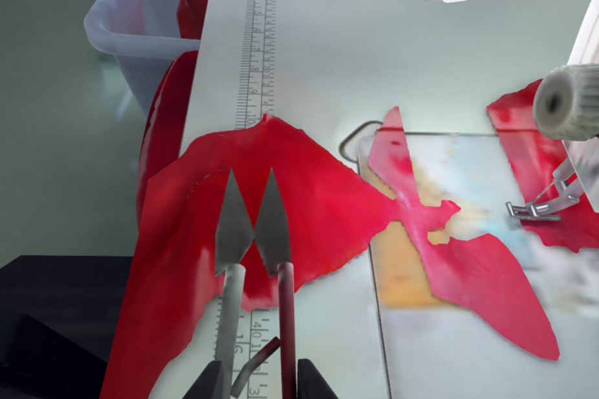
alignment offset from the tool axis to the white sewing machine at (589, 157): Right: 13.2cm, up: 4.1cm.
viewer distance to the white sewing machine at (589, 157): 15.8cm.
